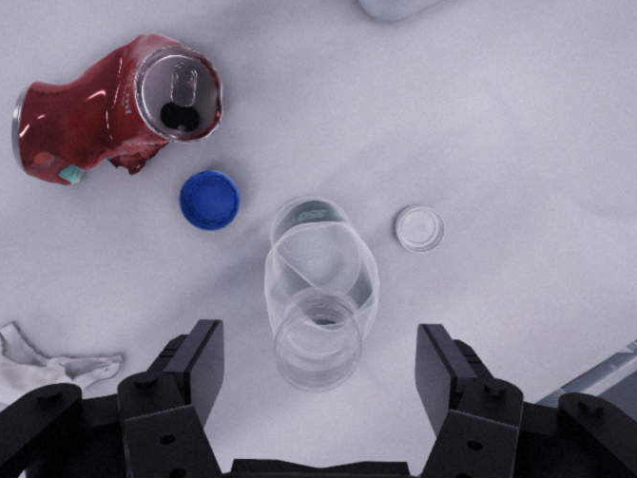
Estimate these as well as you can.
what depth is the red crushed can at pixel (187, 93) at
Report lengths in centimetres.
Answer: 27.1 centimetres.
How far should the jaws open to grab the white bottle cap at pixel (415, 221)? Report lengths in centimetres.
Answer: 3.4 centimetres.
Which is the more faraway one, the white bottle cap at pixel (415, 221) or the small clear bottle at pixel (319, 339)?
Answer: The white bottle cap.
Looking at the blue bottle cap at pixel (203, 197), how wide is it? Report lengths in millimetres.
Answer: 39 millimetres.
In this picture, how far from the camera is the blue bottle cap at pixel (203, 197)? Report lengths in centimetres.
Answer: 32.2 centimetres.
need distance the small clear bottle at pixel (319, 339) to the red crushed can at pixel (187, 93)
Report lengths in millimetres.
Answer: 159 millimetres.
